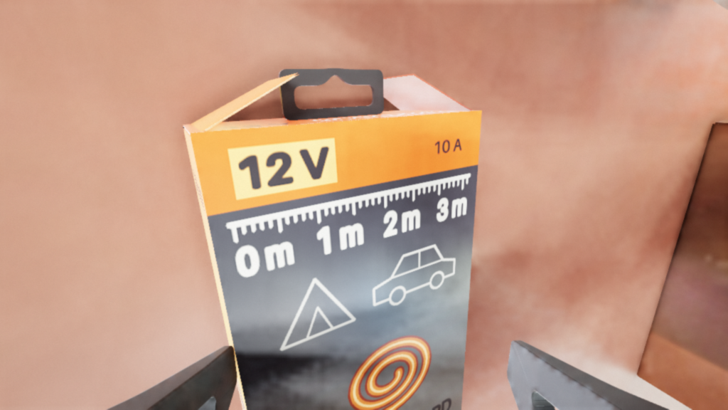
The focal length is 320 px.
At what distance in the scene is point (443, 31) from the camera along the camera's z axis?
170 mm

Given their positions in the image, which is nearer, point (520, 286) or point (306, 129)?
point (306, 129)

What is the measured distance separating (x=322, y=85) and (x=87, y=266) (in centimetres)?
11.5

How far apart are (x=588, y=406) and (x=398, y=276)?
0.070m

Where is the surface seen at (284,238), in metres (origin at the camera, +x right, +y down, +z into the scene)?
(-0.025, 0.010, 0.099)

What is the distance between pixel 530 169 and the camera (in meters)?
0.239

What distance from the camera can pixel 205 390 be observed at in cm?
8.6

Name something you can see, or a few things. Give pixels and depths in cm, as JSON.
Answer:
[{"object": "extension cord box", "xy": [380, 275], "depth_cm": 12.3}]

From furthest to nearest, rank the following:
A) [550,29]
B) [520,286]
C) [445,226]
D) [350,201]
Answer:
1. [520,286]
2. [550,29]
3. [445,226]
4. [350,201]

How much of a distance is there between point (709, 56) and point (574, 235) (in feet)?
0.877

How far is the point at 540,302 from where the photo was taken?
0.298 m

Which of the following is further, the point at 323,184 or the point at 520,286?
the point at 520,286

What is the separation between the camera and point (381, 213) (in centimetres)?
11.6

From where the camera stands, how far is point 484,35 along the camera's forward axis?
0.185 m

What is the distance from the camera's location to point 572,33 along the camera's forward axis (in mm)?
224

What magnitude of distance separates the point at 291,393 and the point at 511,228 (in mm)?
196

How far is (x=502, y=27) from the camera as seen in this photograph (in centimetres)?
19.0

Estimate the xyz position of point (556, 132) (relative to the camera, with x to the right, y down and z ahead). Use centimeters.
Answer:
(14.5, -5.5, 24.4)
